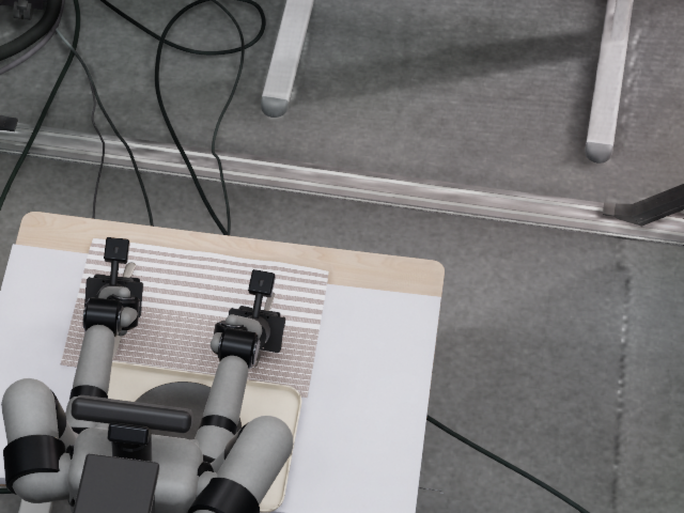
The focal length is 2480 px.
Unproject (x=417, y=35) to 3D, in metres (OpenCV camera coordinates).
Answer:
(0.177, -0.518, 5.813)

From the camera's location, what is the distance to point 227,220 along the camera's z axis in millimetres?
5456

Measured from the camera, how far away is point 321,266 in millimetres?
4635

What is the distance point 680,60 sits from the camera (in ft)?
19.02

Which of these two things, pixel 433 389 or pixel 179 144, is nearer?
pixel 433 389

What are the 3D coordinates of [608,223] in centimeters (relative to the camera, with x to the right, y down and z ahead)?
(58.8, -7.2, 546.3)

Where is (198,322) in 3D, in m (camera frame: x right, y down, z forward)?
(-0.262, 0.120, 4.520)

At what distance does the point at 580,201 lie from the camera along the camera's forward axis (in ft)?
18.05

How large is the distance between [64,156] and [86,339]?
1354mm

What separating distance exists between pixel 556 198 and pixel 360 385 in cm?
119.9

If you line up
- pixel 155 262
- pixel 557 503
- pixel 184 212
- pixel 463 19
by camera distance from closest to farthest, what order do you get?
pixel 155 262 → pixel 557 503 → pixel 184 212 → pixel 463 19

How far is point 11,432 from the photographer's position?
150.33 inches

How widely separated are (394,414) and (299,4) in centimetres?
166.7

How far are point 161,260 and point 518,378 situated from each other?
0.97m

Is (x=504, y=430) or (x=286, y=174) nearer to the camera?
(x=504, y=430)

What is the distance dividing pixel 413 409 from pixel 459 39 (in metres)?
1.60

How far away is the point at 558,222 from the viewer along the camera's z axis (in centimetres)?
546.1

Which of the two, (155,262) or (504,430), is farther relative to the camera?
(504,430)

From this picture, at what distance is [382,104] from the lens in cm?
567.9

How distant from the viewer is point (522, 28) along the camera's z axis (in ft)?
19.16

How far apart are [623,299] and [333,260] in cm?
95.6

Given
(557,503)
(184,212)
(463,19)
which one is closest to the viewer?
(557,503)

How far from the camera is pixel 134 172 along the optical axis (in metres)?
5.53
